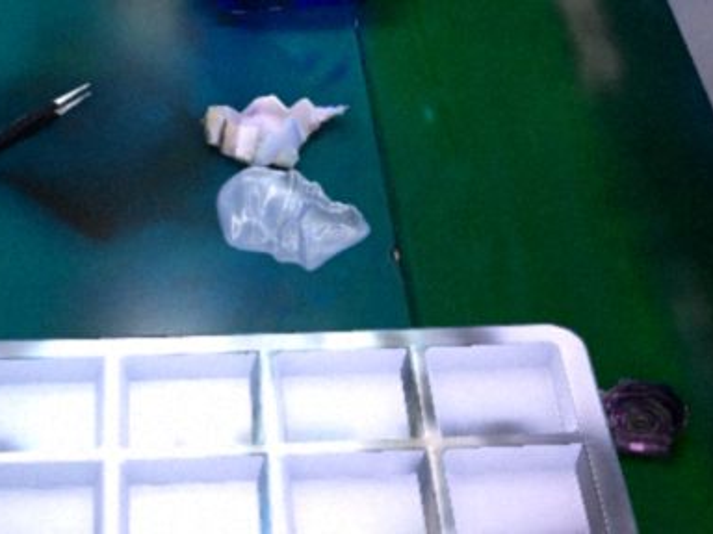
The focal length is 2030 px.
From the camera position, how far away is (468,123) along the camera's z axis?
4.081 feet

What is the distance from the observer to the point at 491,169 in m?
1.207

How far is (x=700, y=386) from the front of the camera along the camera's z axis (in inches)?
41.72

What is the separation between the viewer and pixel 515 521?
705 millimetres

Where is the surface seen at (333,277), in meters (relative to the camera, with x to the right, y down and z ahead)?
(-0.013, 0.006, 1.124)

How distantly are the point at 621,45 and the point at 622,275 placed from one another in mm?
240

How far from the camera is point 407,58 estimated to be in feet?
4.263

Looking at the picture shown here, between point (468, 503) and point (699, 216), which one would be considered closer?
point (468, 503)

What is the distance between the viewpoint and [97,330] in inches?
42.67

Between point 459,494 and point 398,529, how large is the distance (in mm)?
28

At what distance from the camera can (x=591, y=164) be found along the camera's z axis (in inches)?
47.77

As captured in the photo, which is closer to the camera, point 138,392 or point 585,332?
point 138,392

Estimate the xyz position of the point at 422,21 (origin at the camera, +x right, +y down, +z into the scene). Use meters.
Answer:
(0.043, -0.162, 1.335)

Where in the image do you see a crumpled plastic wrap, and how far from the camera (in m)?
(309,217), 1.130 m

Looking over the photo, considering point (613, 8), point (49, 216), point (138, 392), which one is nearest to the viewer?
point (138, 392)

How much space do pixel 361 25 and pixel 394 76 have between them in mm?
64

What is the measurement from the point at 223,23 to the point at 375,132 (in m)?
0.156

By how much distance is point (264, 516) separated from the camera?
0.698 meters
